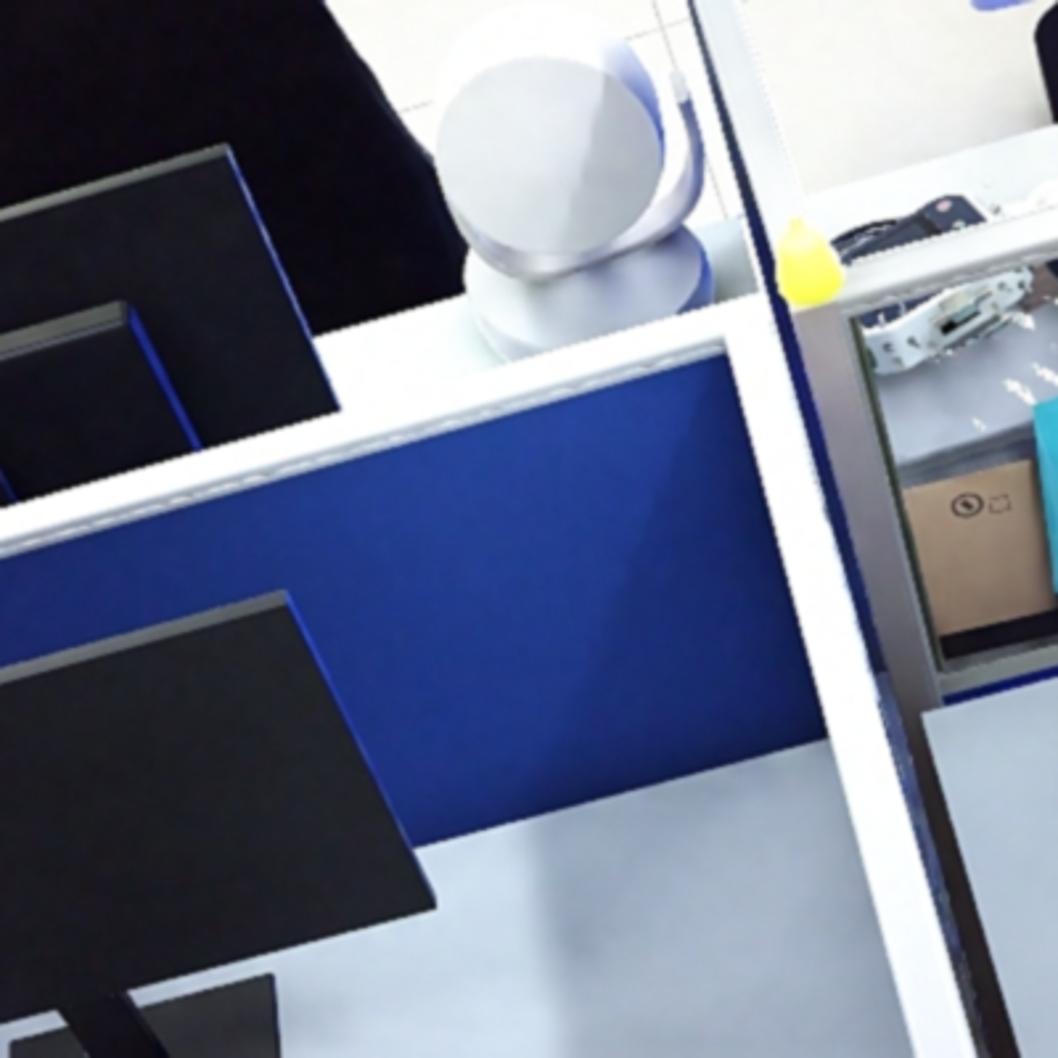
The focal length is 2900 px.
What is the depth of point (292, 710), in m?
1.89
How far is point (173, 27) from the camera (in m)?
2.96
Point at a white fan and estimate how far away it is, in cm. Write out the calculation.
Location: (530, 191)
Edge pixels: (447, 200), (703, 137)
Size in the image = √((703 − 447)² + (200 − 137)²) = 264 px
True size ≈ 23.9 cm
Distance = focal length × true size / size in the image = 2900 × 23.9 / 264 = 262.5 cm
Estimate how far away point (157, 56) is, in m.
2.98
